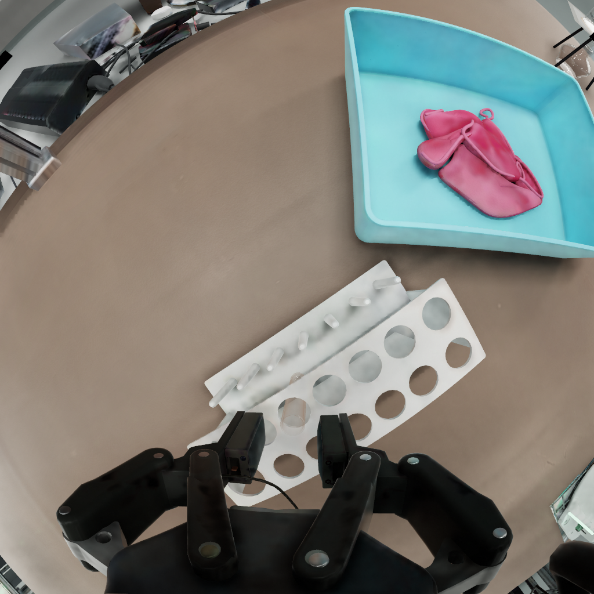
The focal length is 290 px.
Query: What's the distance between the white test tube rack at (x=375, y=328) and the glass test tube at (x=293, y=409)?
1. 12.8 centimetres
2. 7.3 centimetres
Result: 2
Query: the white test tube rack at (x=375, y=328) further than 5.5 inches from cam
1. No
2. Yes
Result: 2
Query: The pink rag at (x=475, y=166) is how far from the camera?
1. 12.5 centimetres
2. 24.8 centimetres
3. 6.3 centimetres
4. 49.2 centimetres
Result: 2
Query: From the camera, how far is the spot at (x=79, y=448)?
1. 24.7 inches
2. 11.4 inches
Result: 2
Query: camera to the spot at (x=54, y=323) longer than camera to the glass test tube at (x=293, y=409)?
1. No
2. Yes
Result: 2
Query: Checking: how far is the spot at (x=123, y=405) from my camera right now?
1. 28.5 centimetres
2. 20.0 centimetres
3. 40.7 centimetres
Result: 1
